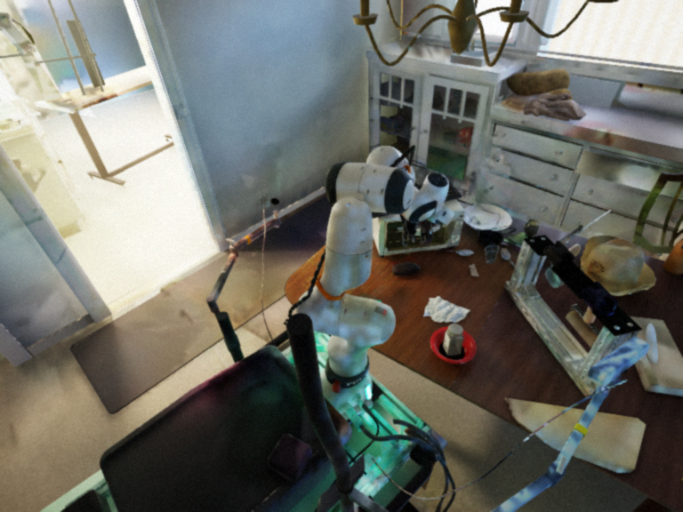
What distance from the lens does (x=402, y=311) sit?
145.2 cm

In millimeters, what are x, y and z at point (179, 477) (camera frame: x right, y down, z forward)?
(-368, 503, 879)

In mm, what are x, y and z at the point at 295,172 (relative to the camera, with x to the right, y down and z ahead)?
(-385, -699, 3259)

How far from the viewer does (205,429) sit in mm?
958

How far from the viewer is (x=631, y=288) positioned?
1.461m

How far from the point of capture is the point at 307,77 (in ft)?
9.603

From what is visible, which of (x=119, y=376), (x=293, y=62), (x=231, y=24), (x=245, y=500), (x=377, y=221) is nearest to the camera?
(x=245, y=500)

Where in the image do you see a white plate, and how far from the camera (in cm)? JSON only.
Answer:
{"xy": [481, 220], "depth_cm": 184.4}

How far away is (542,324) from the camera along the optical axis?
1.318m

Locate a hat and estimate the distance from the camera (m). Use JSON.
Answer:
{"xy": [616, 253], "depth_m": 1.429}

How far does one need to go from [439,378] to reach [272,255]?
1.922 meters

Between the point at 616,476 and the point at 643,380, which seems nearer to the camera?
the point at 616,476

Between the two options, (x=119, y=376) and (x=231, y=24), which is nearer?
(x=119, y=376)

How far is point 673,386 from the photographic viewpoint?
3.719 ft

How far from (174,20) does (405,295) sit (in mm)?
1959

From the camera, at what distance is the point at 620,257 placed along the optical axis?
4.654 ft

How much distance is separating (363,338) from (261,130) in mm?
2295

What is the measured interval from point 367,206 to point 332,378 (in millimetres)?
505

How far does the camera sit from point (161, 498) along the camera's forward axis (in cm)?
84.8
